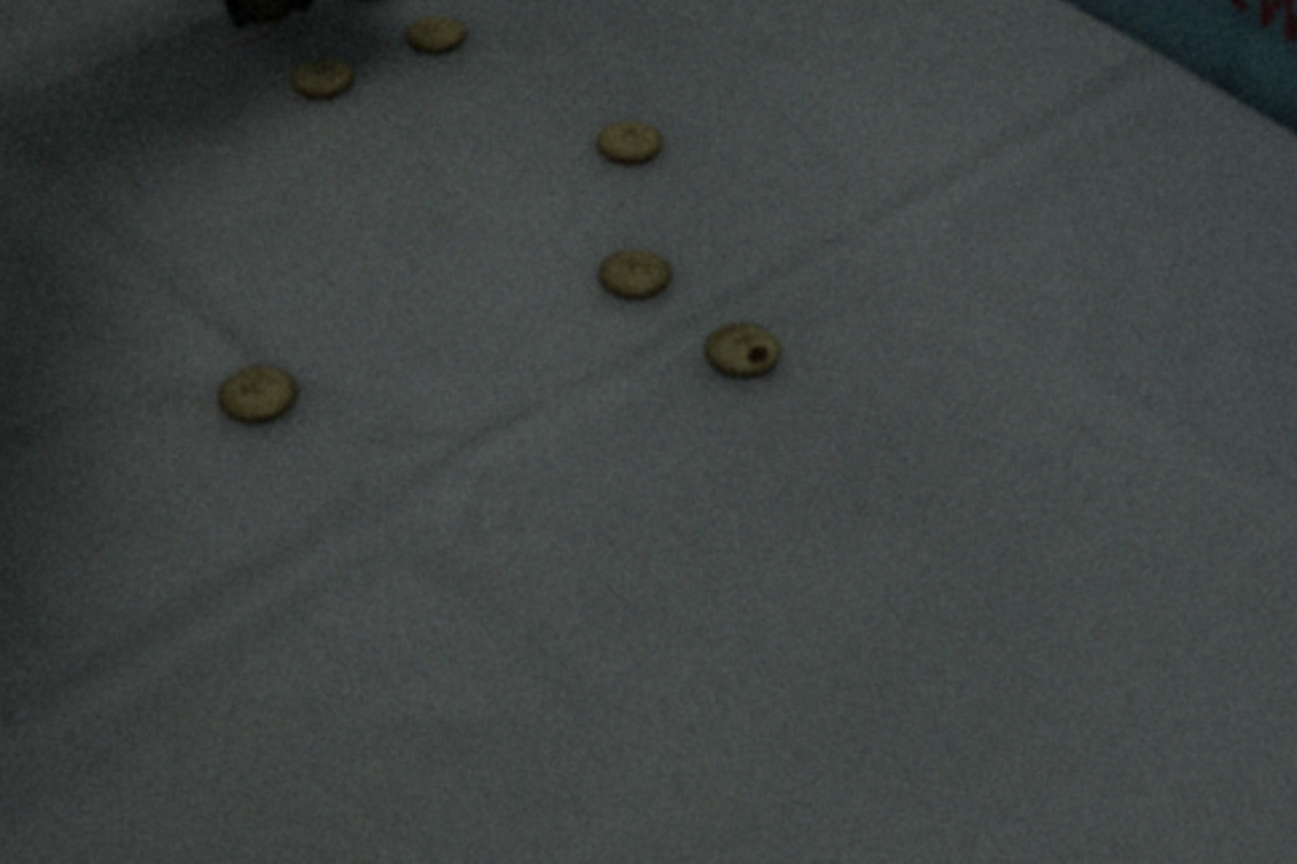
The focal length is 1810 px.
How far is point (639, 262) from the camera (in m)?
0.613
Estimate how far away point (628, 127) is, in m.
0.671
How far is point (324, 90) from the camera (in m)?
0.692
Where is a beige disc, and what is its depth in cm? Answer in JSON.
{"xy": [744, 351], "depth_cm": 58.0}
